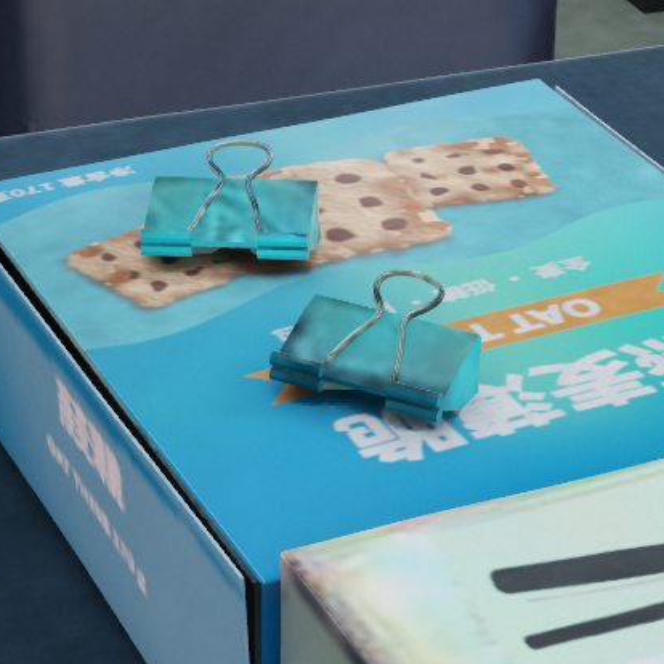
Input: Figure out the depth difference between the spot at pixel [456, 4] and the closer spot at pixel [324, 653]
A: 33.4 inches
B: 19.6 inches
Output: B
Input: What depth would a depth sensor at the camera report for the teal binder clip located at [412, 376]?
A: 70.5 inches
B: 17.9 inches
C: 35.5 inches
Output: B
Input: So how far is the teal binder clip located at [412, 376] from the spot at pixel [210, 45]?
A: 11.5 inches
B: 17.2 inches
Output: B
Input: The spot at pixel [210, 45]: less than 50 inches from camera?
A: No
B: Yes
Output: B
